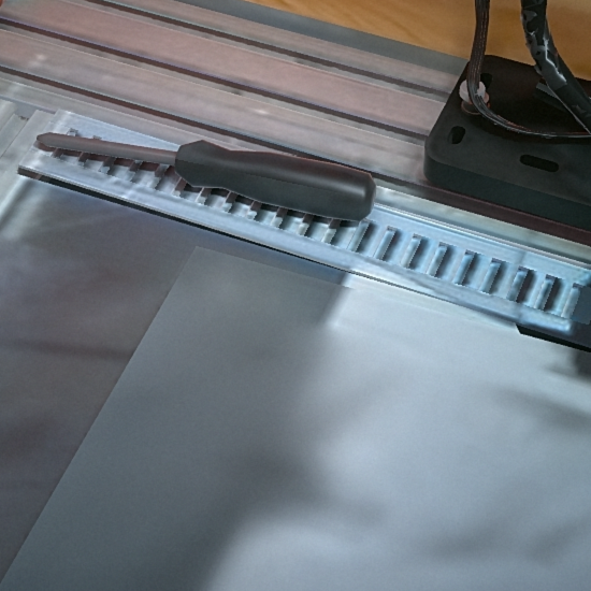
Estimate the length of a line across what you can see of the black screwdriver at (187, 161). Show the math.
Actual size ≈ 14.4 cm
Endpoints: (43, 133), (374, 199)
Size in pixels = √((374 − 43)² + (199 − 133)²) = 338 px
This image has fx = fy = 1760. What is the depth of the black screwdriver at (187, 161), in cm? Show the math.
Depth = focal length × actual size ÷ size in pixels = 1760 × 14.4 ÷ 338 = 75.0 cm
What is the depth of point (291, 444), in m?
0.632
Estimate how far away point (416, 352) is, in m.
0.661
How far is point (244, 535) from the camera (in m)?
0.606
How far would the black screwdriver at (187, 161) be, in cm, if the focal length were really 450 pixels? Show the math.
Depth = focal length × actual size ÷ size in pixels = 450 × 14.4 ÷ 338 = 19.2 cm
